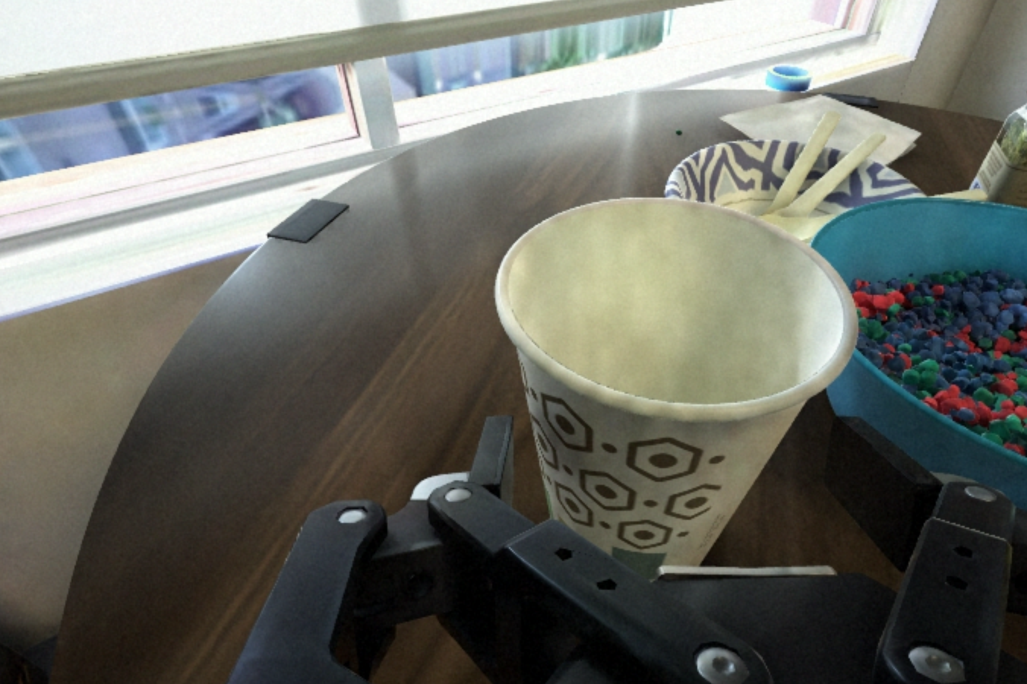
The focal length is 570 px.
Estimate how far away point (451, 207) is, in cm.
40.0
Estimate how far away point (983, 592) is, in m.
0.079
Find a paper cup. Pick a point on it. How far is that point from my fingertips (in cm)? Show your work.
Where the fingertips would meet: at (660, 429), depth ~ 16.9 cm
Paper cup: at (669, 359), depth ~ 20.9 cm
Ahead = object depth - fingertip depth = 20.9 - 16.9 = 4.0 cm
Right of the fingertips ~ 1.0 cm
Down from the fingertips ~ -1.9 cm
Straight-line distance = sqrt(ahead**2 + right**2 + down**2) = sqrt(4.0**2 + 1.0**2 + (-1.9)**2) = 4.5 cm
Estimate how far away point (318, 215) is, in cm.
38.5
